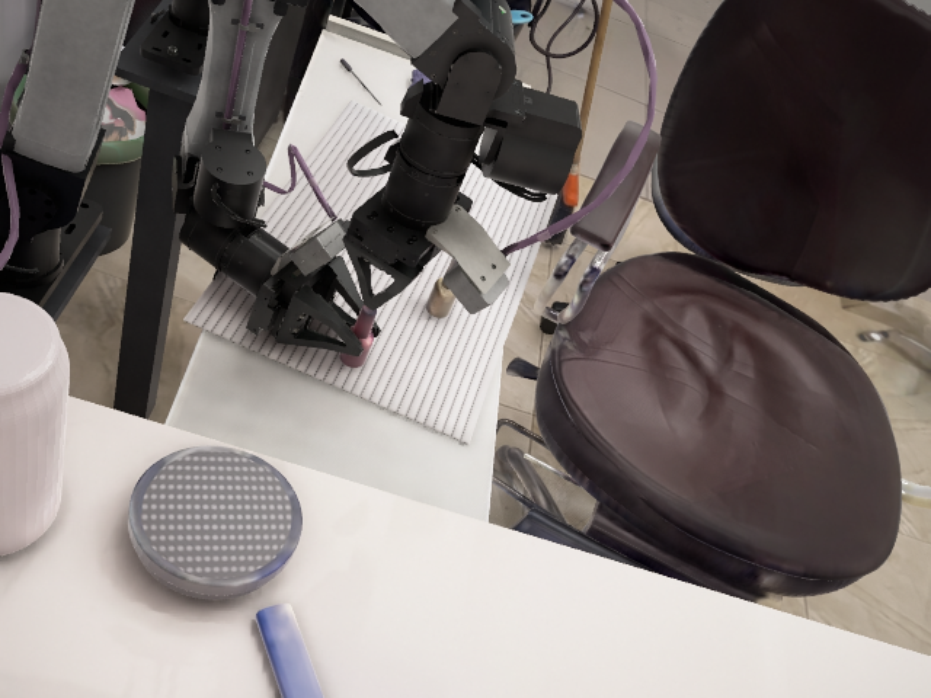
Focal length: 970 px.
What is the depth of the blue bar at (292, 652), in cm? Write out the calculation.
Real size: about 2.3 cm
Endpoints: (269, 661), (306, 648)
Size in pixels = sqrt((306 - 269)^2 + (661 - 648)^2) = 39 px
Distance from the camera = focal length * real size / size in pixels = 970 * 2.3 / 39 = 57.2 cm
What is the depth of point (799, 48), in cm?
124.8
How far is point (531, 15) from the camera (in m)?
1.902
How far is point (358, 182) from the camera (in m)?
1.126
